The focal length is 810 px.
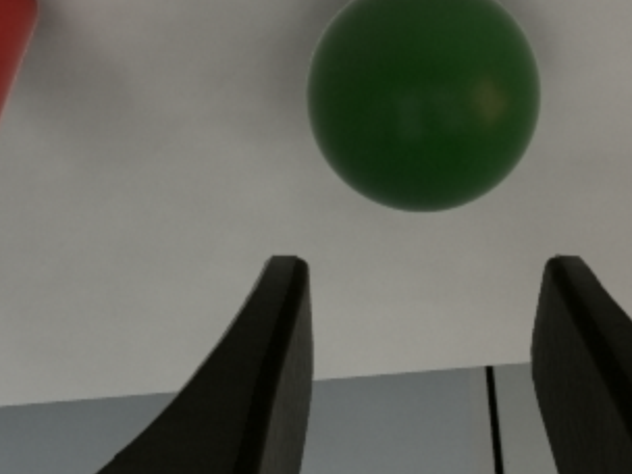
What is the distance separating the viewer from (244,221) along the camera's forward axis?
22.9 centimetres

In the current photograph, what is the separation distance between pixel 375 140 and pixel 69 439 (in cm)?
27.9

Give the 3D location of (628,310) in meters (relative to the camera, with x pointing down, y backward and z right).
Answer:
(0.024, -0.263, 0.104)

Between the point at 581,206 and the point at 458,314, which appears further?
the point at 458,314

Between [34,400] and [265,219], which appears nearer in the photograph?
[265,219]

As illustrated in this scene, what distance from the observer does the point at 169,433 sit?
0.091 metres

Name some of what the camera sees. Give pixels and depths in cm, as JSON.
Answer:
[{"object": "green ball", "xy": [445, 82], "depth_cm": 13.1}]

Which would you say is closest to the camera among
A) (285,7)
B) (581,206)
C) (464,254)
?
(285,7)

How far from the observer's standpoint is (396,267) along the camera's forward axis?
0.246m

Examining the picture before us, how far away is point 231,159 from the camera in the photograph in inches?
8.14

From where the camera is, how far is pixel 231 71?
7.14 inches

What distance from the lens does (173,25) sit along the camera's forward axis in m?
0.171

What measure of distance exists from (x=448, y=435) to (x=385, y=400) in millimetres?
30

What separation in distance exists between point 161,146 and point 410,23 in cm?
9.1

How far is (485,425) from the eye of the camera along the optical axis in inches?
12.69

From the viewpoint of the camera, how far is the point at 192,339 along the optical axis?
0.952 feet

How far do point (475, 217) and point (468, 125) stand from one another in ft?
0.305

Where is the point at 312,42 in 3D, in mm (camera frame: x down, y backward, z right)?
(-42, -173, 0)
